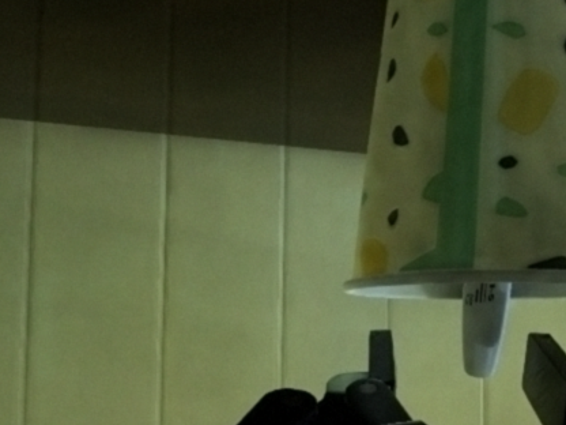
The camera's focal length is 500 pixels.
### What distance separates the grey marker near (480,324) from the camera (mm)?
163 millimeters.

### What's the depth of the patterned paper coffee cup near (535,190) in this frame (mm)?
106 millimeters.

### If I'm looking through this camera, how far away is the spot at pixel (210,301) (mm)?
365 millimeters.

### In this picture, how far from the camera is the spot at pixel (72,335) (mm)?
352 millimeters.

